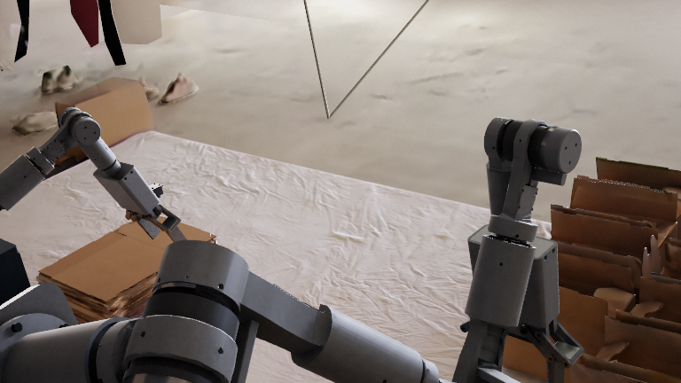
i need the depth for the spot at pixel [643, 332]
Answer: 1299 mm.
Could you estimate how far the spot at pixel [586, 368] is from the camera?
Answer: 1239 mm.
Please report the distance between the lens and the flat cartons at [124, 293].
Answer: 1809 mm.
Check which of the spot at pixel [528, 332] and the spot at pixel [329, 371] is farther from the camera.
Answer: The spot at pixel [528, 332].
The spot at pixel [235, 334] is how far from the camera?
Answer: 771 mm.
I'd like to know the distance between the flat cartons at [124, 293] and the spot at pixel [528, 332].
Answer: 950 mm.
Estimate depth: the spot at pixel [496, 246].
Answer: 975 mm.
